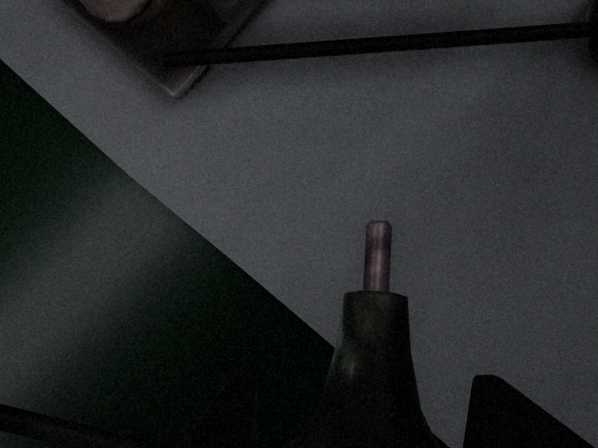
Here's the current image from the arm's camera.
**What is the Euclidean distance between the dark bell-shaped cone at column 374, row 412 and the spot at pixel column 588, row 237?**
about 83 millimeters

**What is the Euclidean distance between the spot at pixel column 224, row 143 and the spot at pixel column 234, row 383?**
about 71 millimeters

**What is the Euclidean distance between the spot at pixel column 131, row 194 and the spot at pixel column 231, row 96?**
about 27 millimeters

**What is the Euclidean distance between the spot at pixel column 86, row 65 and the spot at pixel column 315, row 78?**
about 44 millimeters

